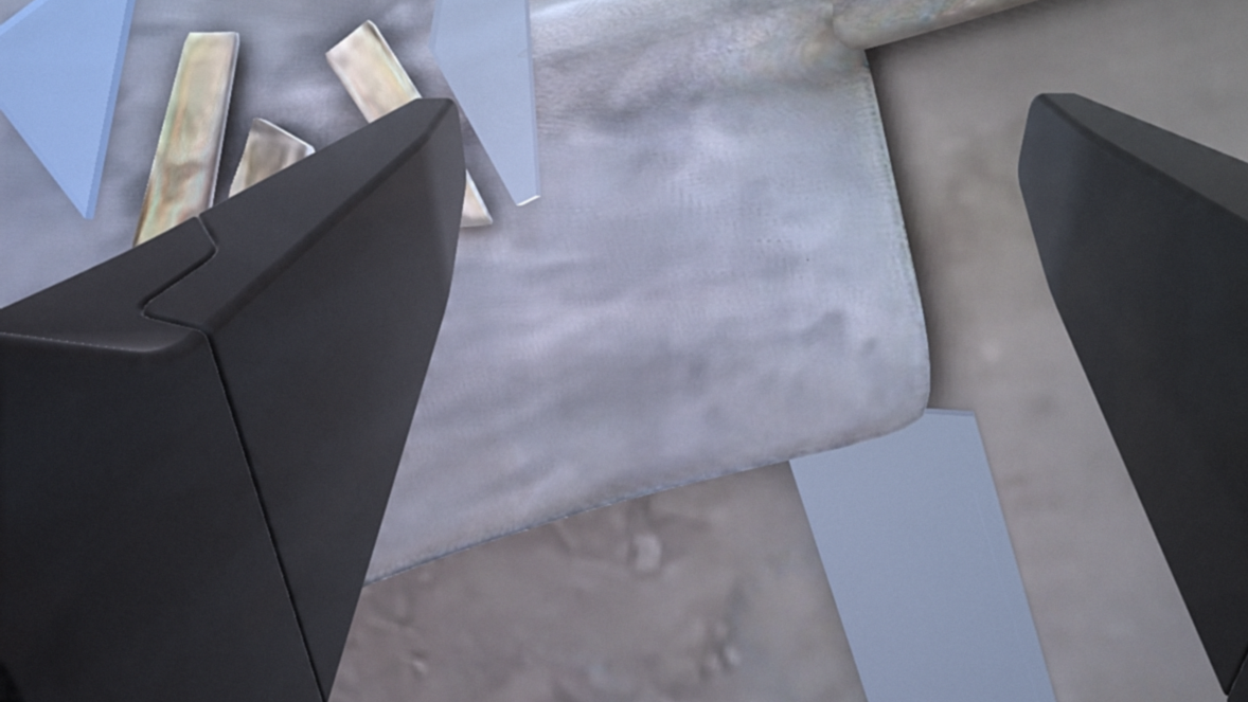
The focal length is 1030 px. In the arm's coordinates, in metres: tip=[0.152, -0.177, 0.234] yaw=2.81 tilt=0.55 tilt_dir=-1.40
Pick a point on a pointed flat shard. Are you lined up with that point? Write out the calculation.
Pointed flat shard: at (466, 40)
Going straight down, the gripper lands at: (872, 123)
Offset right in the picture ≈ -0.093 m
Offset up in the picture ≈ 0.021 m
Picture right, in the arm's axes = (cos(yaw), sin(yaw)) = (cos(2.81), sin(2.81)) = (-0.946, 0.326)
Picture up, in the arm's axes = (-sin(yaw), cos(yaw)) = (-0.326, -0.946)
Move = offset right * picture right + offset up * picture up = -0.093 * (-0.946, 0.326) + 0.021 * (-0.326, -0.946) = (0.081, -0.050) m
Target = tip + move = (0.152, -0.177) + (0.081, -0.050) = (0.233, -0.227) m
Distance to move = sqrt(0.081^2 + (-0.050)^2) = 0.095 m
Lined up (within 0.02 m)? 0.095 >= 0.02, so no
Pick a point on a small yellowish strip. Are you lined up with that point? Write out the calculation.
Small yellowish strip: at (197, 106)
Going straight down, the gripper lands at: (872, 123)
Offset right in the picture ≈ -0.158 m
Offset up in the picture ≈ 0.006 m
Picture right, in the arm's axes = (cos(yaw), sin(yaw)) = (cos(2.81), sin(2.81)) = (-0.946, 0.326)
Picture up, in the arm's axes = (-sin(yaw), cos(yaw)) = (-0.326, -0.946)
Move = offset right * picture right + offset up * picture up = -0.158 * (-0.946, 0.326) + 0.006 * (-0.326, -0.946) = (0.148, -0.057) m
Target = tip + move = (0.152, -0.177) + (0.148, -0.057) = (0.300, -0.234) m
Distance to move = sqrt(0.148^2 + (-0.057)^2) = 0.159 m
Lined up (within 0.02 m)? 0.159 >= 0.02, so no
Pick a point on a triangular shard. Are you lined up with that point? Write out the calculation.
Triangular shard: at (61, 53)
Going straight down, the gripper lands at: (872, 123)
Offset right in the picture ≈ -0.192 m
Offset up in the picture ≈ 0.019 m
Picture right, in the arm's axes = (cos(yaw), sin(yaw)) = (cos(2.81), sin(2.81)) = (-0.946, 0.326)
Picture up, in the arm's axes = (-sin(yaw), cos(yaw)) = (-0.326, -0.946)
Move = offset right * picture right + offset up * picture up = -0.192 * (-0.946, 0.326) + 0.019 * (-0.326, -0.946) = (0.175, -0.081) m
Target = tip + move = (0.152, -0.177) + (0.175, -0.081) = (0.327, -0.258) m
Distance to move = sqrt(0.175^2 + (-0.081)^2) = 0.193 m
Lined up (within 0.02 m)? 0.193 >= 0.02, so no
